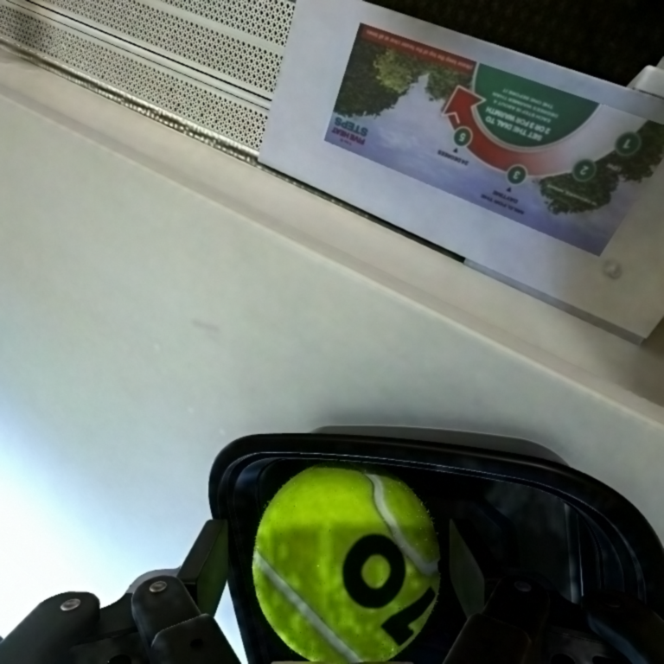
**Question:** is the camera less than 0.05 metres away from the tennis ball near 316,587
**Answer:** nope

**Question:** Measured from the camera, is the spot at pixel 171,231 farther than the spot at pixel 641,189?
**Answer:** nope

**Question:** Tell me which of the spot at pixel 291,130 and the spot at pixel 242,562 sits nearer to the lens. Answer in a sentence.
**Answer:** Pretty sure it's the spot at pixel 242,562.

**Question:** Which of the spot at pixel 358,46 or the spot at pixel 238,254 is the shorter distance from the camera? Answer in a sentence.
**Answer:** The closer one is the spot at pixel 238,254.

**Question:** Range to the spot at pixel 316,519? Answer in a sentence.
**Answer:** It's about 0.142 metres away.

